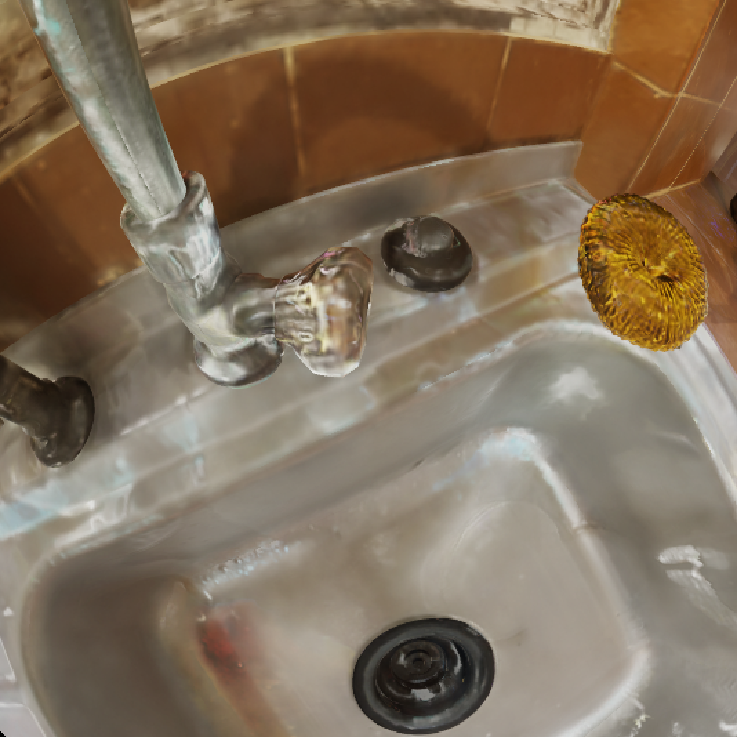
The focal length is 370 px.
What's the camera's distance to the gold ribbed disc at (627, 273), in mm?

144mm

Which is the more distant of the chrome gooseneck tap at (82, 68) and the black knob at (432, 250)?

The black knob

Is the tap knob at (337, 304) less than 210mm from the camera? (yes/no)

Yes

